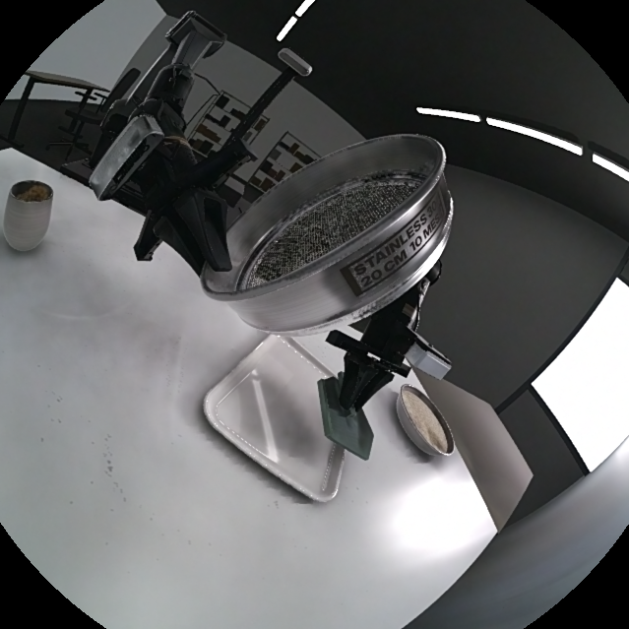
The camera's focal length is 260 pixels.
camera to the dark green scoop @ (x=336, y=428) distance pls 30.9 cm
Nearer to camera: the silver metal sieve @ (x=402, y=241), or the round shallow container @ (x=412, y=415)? The silver metal sieve
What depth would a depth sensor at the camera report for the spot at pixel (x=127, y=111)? 33.4 cm
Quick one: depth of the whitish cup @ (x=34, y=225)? 16.9 cm
